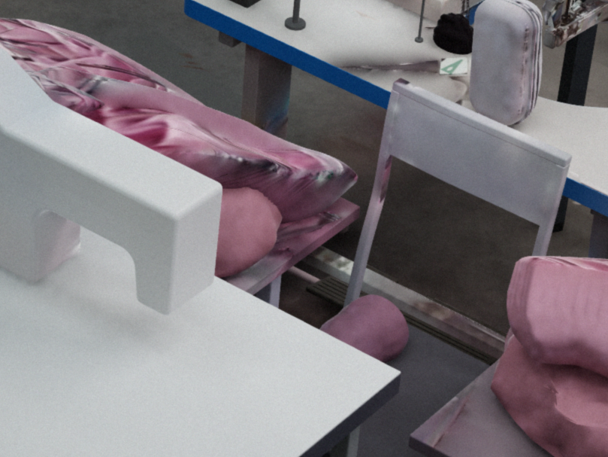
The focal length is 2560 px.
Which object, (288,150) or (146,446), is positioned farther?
(288,150)

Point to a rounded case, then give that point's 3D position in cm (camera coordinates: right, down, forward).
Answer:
[500,17], at (33.9, -36.4, 442.5)

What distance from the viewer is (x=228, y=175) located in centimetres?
430.8

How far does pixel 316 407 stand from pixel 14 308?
51.4 cm

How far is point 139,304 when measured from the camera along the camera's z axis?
4043 mm

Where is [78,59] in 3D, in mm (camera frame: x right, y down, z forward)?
(-404, -302, 4590)

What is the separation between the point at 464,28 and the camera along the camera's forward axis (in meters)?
4.714

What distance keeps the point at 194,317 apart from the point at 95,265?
0.204m

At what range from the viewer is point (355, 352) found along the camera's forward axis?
13.077 feet

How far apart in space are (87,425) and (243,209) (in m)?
0.650

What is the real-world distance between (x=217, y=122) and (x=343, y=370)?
0.686 metres

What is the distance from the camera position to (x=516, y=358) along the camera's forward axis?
162.43 inches

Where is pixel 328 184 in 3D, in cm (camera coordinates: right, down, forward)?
(4.3, -7.7, 443.7)

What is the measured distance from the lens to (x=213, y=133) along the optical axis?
4384 millimetres

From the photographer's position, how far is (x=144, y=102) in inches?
171.66

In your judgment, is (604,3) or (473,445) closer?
(473,445)

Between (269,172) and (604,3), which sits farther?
(604,3)

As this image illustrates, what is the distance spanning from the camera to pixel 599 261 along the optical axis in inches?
163.29

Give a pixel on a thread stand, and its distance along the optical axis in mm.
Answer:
[297,22], 4769 mm
